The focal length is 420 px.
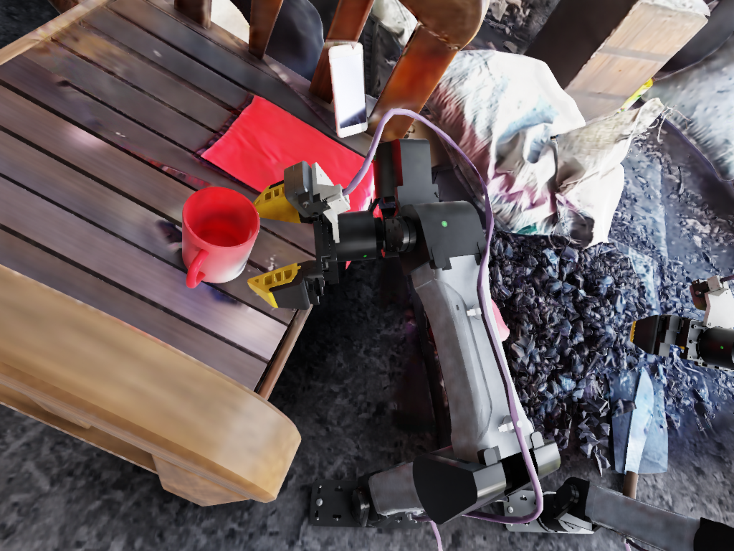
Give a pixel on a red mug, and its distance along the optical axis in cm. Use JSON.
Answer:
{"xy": [221, 234], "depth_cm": 53.7}

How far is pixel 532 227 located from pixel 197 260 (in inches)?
35.10

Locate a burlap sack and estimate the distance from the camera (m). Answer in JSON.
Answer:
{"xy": [609, 142], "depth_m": 0.939}

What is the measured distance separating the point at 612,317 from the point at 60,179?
3.531 feet

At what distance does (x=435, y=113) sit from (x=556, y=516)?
3.164 feet

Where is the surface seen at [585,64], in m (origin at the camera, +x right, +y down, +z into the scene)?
(0.636, -0.613, 1.230)

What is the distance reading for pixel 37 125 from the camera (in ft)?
1.689

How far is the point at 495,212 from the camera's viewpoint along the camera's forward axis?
112.0cm

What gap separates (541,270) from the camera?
1003 millimetres

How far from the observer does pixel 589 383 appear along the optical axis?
0.954m

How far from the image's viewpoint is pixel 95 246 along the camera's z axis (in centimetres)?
47.8

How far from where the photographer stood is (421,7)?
545 mm

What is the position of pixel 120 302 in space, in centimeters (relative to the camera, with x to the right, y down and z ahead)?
(-27.0, 2.9, 46.1)

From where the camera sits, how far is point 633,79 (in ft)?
4.315

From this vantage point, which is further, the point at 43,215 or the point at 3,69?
the point at 3,69

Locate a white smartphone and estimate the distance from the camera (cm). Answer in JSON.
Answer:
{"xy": [355, 94], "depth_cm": 67.1}

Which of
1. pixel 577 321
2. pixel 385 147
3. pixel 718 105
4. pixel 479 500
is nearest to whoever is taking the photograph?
pixel 479 500

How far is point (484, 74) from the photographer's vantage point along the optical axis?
111.0 centimetres

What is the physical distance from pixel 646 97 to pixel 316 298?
67.60 inches

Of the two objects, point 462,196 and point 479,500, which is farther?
point 462,196
